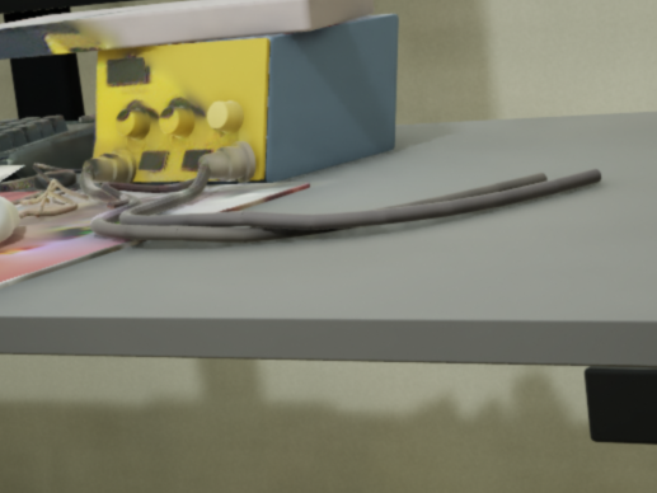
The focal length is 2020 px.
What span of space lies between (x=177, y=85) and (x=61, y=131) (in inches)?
7.78

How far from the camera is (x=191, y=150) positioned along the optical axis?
129.6 cm

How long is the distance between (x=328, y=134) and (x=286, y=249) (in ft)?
1.012

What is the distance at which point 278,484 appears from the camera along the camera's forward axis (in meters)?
2.037

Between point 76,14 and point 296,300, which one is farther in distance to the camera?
point 76,14

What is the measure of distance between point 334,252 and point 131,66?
39.1cm

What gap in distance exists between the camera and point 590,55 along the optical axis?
5.783 ft

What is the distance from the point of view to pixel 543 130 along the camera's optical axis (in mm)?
1383

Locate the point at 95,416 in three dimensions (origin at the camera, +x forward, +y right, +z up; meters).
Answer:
(2.148, -0.247, -0.180)

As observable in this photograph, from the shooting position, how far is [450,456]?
192.2 cm

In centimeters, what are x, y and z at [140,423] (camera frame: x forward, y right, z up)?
(211.8, -19.7, -18.5)

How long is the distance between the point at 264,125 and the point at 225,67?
0.050m

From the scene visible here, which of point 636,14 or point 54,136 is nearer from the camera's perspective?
point 54,136

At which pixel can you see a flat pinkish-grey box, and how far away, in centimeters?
(18,33), 136.2 centimeters

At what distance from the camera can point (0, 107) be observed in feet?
6.995

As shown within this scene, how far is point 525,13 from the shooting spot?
1.788 meters

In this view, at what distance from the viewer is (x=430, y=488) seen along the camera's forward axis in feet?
6.370

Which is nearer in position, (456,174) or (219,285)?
(219,285)
